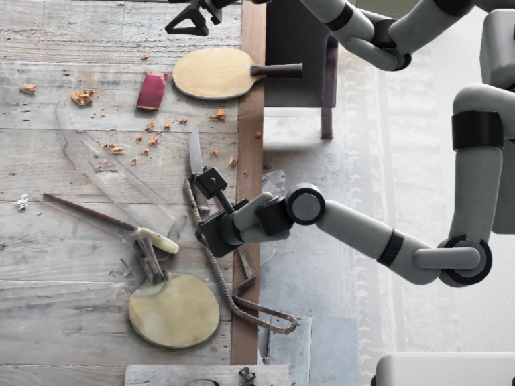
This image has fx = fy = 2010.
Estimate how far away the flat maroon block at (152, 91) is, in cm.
402.0
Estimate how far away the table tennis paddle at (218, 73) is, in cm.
395.8
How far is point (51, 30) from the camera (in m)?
4.063
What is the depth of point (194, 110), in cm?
388.7
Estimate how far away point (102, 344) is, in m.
3.436
